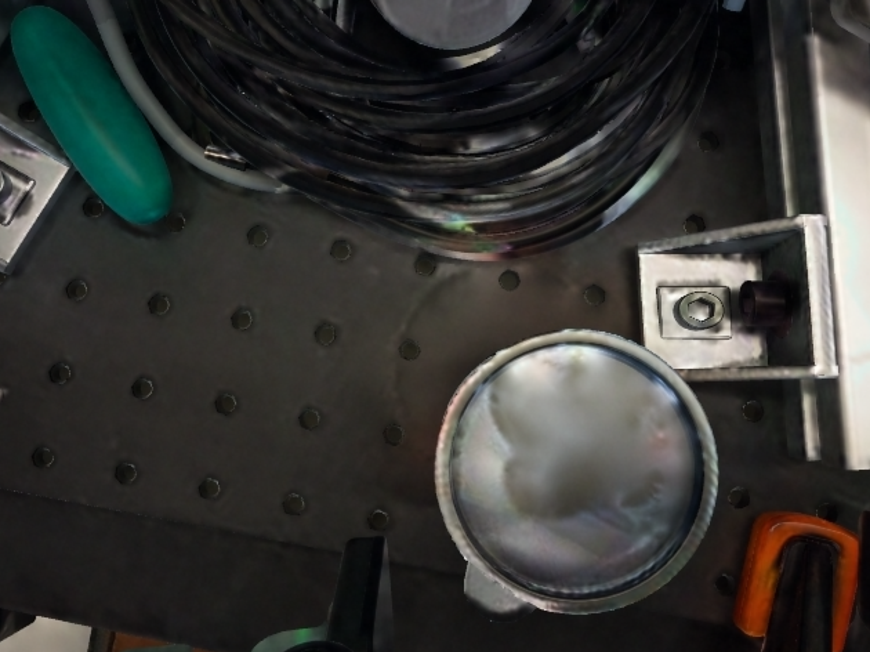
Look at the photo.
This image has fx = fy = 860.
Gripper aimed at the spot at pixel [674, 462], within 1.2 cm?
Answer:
no
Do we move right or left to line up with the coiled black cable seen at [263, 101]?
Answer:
left
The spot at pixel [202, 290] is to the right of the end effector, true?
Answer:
no
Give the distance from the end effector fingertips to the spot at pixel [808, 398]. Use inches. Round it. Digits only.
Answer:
4
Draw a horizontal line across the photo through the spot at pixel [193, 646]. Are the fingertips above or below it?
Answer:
above
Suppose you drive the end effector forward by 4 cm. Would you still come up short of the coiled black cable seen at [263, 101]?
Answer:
yes
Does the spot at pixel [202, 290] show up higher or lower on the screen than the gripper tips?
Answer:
higher
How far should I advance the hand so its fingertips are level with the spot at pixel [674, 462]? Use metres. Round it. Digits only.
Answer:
0.03
